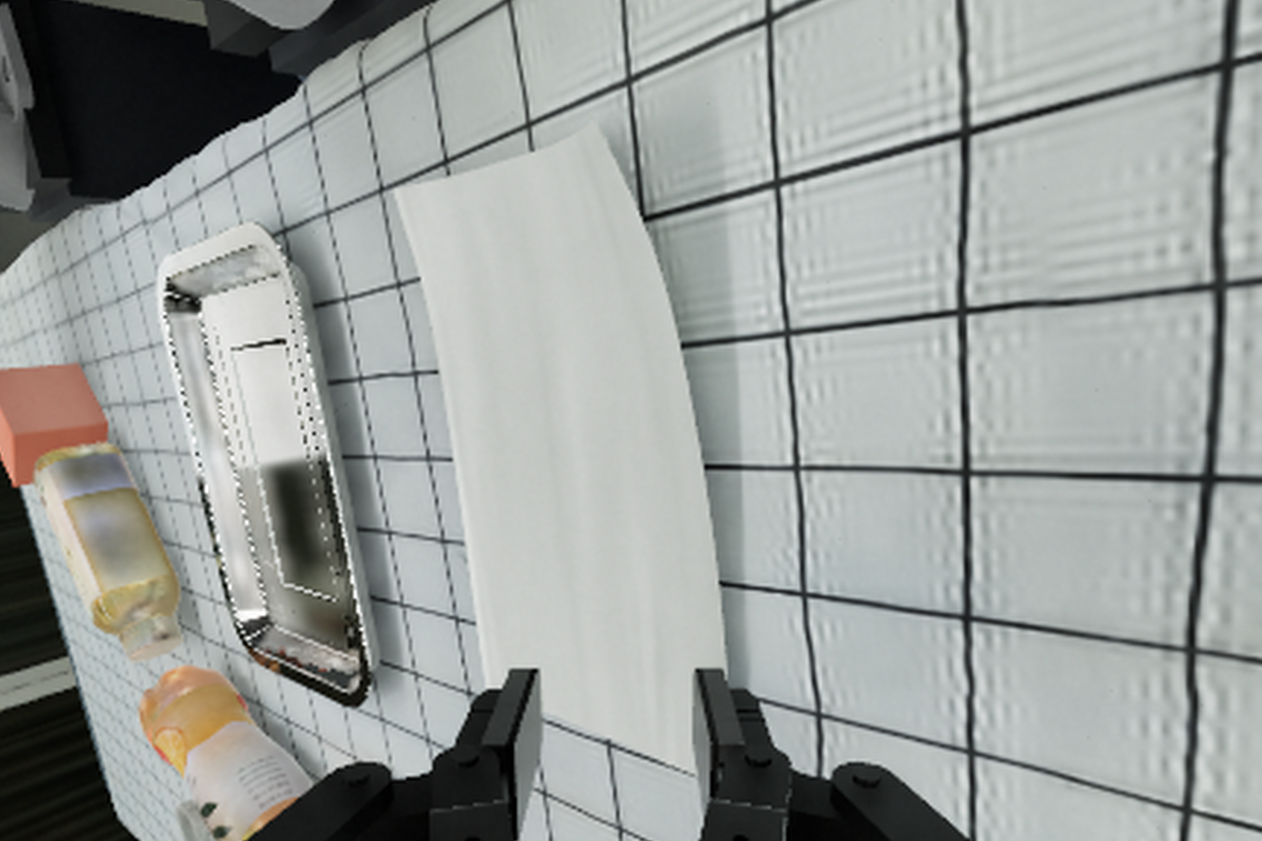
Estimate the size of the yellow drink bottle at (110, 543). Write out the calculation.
Physical size ≈ 15.5 cm
Opposite edges: (69, 446), (143, 621)
Size in pixels = √((143 - 69)² + (621 - 446)²) = 190 px
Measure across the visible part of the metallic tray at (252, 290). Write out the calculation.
Physical size ≈ 25.4 cm
Opposite edges: (220, 234), (311, 688)
Size in pixels = √((311 - 220)² + (688 - 234)²) = 463 px
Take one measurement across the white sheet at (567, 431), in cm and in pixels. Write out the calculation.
Physical size ≈ 21.5 cm
Opposite edges: (517, 158), (625, 744)
Size in pixels = √((625 - 517)² + (744 - 158)²) = 596 px
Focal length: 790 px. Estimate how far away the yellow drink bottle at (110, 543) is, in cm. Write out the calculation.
Depth = focal length × physical size / size in pixels = 790 × 15.5 / 190 = 64.4 cm
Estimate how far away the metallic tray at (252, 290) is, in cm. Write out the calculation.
Depth = focal length × physical size / size in pixels = 790 × 25.4 / 463 = 43.3 cm
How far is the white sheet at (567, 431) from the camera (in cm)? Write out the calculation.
Depth = focal length × physical size / size in pixels = 790 × 21.5 / 596 = 28.5 cm
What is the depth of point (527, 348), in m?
0.291
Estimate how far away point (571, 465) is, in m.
0.289
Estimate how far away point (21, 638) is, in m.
1.272
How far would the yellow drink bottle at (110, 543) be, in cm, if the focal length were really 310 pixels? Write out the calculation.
Depth = focal length × physical size / size in pixels = 310 × 15.5 / 190 = 25.3 cm
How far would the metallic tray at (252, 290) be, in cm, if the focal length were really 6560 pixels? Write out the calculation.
Depth = focal length × physical size / size in pixels = 6560 × 25.4 / 463 = 359.9 cm
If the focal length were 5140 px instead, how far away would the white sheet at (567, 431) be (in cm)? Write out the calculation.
Depth = focal length × physical size / size in pixels = 5140 × 21.5 / 596 = 185.4 cm
